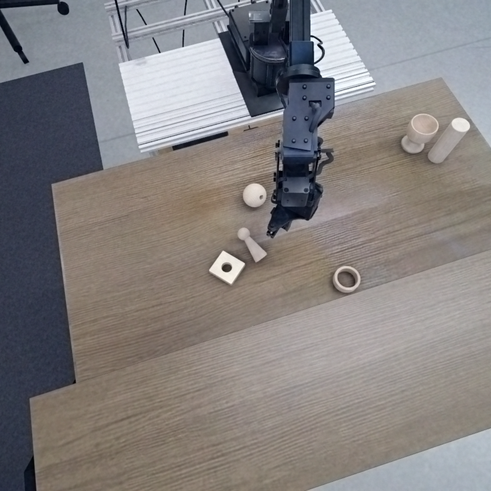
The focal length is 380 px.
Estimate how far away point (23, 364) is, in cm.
128.9
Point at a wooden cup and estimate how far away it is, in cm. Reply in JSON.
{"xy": [416, 129], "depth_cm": 67.2}
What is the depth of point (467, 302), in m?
0.456
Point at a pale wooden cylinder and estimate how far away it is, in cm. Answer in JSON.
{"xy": [458, 128], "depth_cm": 60.7}
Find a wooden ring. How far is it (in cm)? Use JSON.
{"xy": [343, 290], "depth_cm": 59.4}
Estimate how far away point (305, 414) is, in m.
0.418
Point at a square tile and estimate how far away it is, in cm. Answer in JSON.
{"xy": [225, 260], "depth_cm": 62.6}
